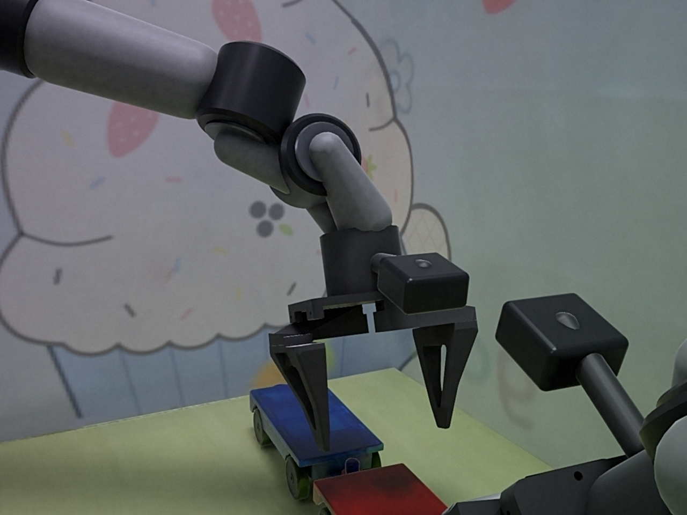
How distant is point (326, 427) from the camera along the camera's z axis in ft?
1.588

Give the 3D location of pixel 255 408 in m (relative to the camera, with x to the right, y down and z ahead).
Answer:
(-0.085, 0.147, 0.714)

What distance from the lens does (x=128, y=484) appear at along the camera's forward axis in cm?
62.2

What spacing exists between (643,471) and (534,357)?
6.9cm

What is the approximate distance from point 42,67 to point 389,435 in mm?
446

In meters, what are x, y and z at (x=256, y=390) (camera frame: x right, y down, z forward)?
(-0.084, 0.128, 0.709)

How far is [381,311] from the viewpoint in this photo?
0.491 metres

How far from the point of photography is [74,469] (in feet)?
2.120

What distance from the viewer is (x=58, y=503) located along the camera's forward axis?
0.592 metres

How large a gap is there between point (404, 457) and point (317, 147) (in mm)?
325

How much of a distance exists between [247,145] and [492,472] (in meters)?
0.362

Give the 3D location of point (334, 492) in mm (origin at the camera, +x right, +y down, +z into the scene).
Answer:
(-7, 169, 528)

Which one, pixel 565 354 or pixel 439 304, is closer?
pixel 565 354

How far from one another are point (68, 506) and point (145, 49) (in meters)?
0.364

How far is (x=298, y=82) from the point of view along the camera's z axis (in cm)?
50.0

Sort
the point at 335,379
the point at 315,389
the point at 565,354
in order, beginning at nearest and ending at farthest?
the point at 565,354
the point at 315,389
the point at 335,379

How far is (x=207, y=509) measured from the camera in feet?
1.917

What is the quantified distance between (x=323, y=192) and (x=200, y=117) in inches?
3.80

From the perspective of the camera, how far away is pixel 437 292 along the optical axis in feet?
1.383

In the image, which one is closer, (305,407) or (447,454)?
(305,407)

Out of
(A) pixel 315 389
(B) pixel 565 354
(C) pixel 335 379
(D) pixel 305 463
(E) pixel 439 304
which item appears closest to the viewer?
(B) pixel 565 354

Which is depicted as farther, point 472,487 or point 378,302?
point 472,487

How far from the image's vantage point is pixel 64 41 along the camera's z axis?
1.569 feet
